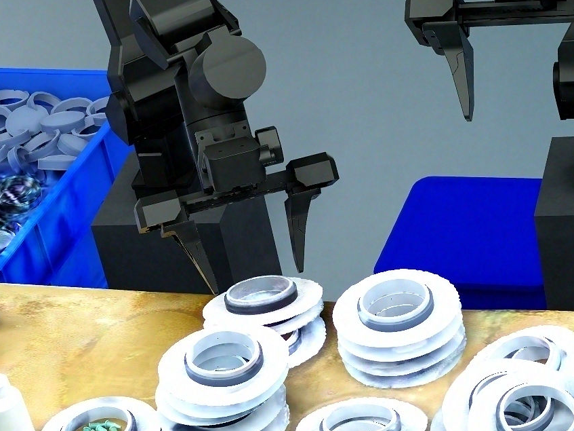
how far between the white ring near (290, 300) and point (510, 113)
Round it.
1.6 m

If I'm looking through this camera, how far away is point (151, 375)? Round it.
1.8 m

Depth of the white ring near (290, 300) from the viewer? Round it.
1.8 m

